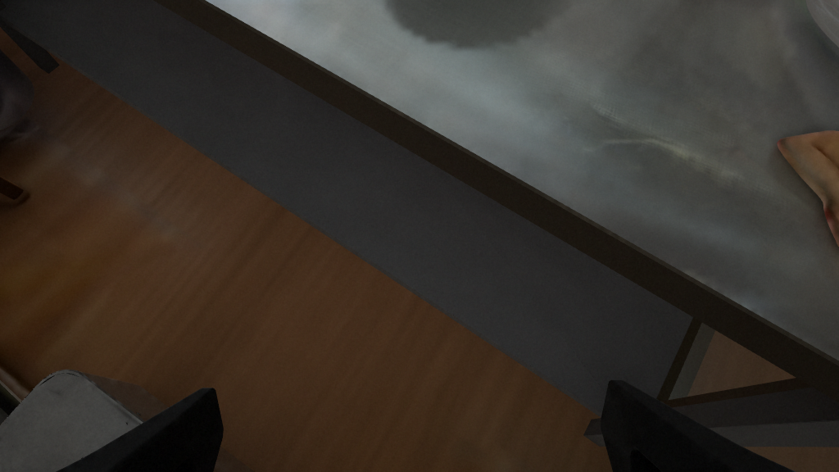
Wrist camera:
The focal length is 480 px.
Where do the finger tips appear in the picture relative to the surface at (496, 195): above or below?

below

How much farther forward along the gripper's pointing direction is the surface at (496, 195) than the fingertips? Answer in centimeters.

27 centimeters

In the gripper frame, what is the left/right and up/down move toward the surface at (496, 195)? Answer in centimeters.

7 centimeters to the right, then 4 centimeters down

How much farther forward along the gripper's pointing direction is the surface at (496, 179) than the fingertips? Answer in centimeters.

26 centimeters

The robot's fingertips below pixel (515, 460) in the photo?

no

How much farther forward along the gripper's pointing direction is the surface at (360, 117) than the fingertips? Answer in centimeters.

32 centimeters

